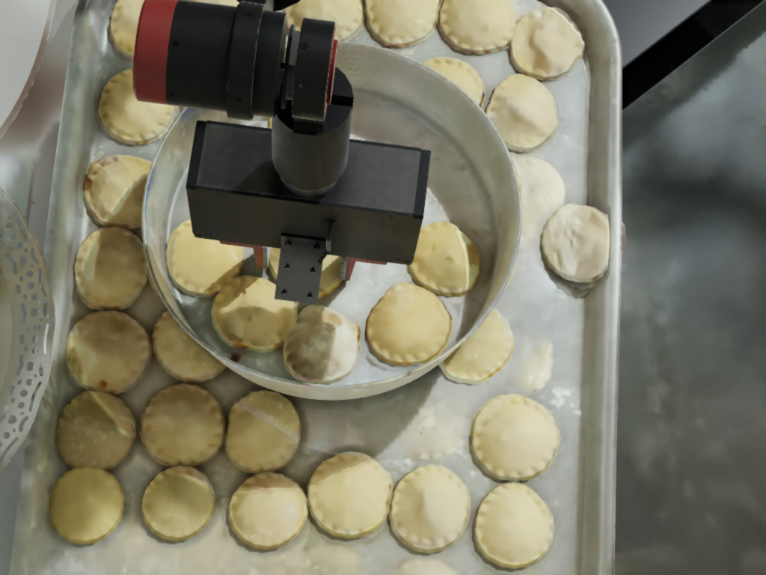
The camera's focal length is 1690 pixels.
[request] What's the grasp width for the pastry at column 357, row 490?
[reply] About 57 millimetres, judging by the image.
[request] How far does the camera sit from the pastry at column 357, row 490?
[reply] Its depth is about 1115 millimetres.
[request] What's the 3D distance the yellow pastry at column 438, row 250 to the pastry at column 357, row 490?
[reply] ~173 millimetres
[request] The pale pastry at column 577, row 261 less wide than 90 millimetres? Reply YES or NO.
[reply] YES
